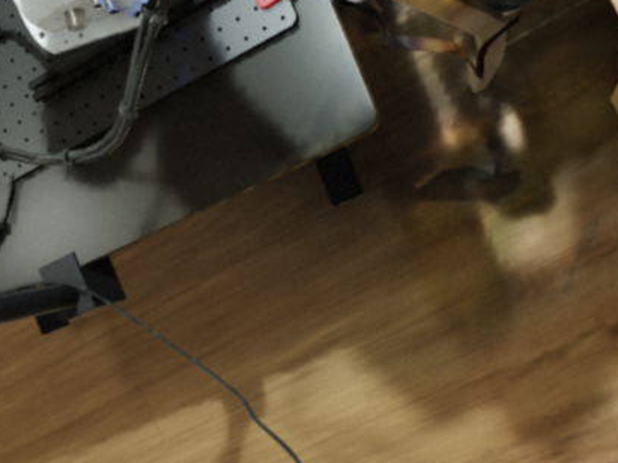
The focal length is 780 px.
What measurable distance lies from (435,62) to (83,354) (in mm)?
1109

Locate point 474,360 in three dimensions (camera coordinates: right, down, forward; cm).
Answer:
(35.2, 27.3, 164.7)

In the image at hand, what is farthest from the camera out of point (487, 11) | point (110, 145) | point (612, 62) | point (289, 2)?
point (612, 62)

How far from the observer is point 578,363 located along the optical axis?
5.183 feet

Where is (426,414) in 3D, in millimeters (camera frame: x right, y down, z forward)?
(256, 398, 1686)

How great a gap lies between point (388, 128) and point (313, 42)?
2.574 ft

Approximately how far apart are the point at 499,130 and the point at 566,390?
55.2 cm

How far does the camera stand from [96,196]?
101.7 cm

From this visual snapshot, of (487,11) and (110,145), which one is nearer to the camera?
(110,145)

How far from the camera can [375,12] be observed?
91.4cm

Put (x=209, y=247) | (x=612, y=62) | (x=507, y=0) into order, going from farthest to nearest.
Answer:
(x=209, y=247) > (x=612, y=62) > (x=507, y=0)

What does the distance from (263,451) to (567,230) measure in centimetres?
84.9

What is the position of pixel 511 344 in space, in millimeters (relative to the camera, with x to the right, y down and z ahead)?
(425, 237, 1620)

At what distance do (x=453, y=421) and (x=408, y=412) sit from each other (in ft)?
0.326

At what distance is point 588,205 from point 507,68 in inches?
12.68

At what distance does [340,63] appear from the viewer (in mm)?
907

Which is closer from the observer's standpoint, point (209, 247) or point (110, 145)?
point (110, 145)

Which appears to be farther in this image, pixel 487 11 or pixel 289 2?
pixel 487 11

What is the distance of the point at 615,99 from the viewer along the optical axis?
57.41 inches

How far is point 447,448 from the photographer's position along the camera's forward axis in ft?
5.494

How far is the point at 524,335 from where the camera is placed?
5.288ft

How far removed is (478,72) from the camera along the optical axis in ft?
3.644

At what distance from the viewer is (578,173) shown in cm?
156.3
